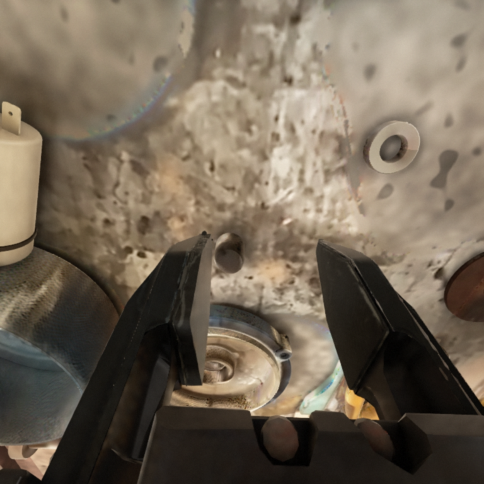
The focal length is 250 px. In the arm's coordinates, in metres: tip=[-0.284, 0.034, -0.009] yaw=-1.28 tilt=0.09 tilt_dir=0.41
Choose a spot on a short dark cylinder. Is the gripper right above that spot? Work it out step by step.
Short dark cylinder: at (232, 261)
Spot straight below the gripper: (259, 209)
Error right in the image ~ -0.013 m
Error up in the image ~ -0.022 m
Image right, in the arm's axes = (cos(yaw), sin(yaw)) = (cos(-1.28), sin(-1.28)) = (0.287, -0.958)
Image up, in the arm's axes = (-sin(yaw), cos(yaw)) = (0.958, 0.287)
Move = error right * image right + error up * image up = -0.013 * (0.287, -0.958) + (-0.022) * (0.958, 0.287) = (-0.025, 0.006) m
New position = tip + move = (-0.284, 0.034) + (-0.025, 0.006) = (-0.309, 0.040) m
Distance to move = sqrt((-0.025)**2 + 0.006**2) = 0.026 m
Lined up (within 0.02 m)? 0.026 >= 0.02, so no
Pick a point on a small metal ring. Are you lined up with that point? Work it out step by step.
Small metal ring: at (404, 157)
Spot straight below the gripper: (259, 209)
Error right in the image ~ 0.064 m
Error up in the image ~ 0.032 m
Image right, in the arm's axes = (cos(yaw), sin(yaw)) = (cos(-1.28), sin(-1.28)) = (0.287, -0.958)
Image up, in the arm's axes = (-sin(yaw), cos(yaw)) = (0.958, 0.287)
Move = error right * image right + error up * image up = 0.064 * (0.287, -0.958) + 0.032 * (0.958, 0.287) = (0.049, -0.052) m
New position = tip + move = (-0.284, 0.034) + (0.049, -0.052) = (-0.235, -0.018) m
Distance to move = sqrt(0.049**2 + (-0.052)**2) = 0.071 m
Lined up (within 0.02 m)? 0.071 >= 0.02, so no
